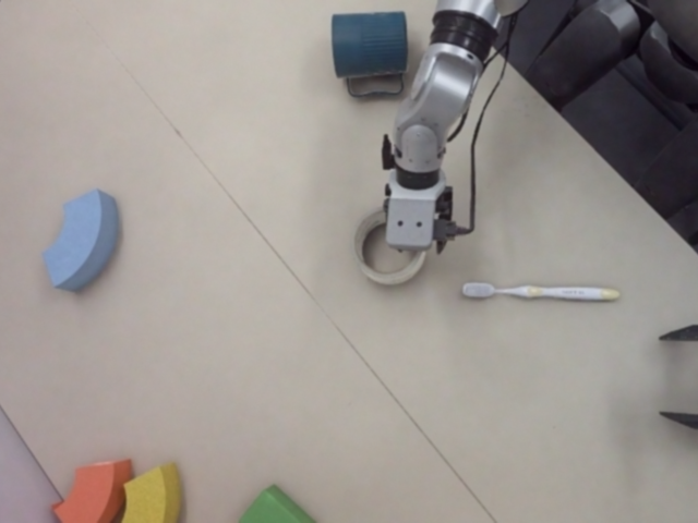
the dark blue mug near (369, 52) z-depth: 876 mm
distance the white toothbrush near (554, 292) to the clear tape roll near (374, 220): 239 mm
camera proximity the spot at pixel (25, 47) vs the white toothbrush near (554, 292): the white toothbrush near (554, 292)
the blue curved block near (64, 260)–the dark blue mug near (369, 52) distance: 471 mm
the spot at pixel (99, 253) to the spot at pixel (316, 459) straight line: 389 mm
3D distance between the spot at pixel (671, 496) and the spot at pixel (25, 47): 1051 mm
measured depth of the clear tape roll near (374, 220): 880 mm
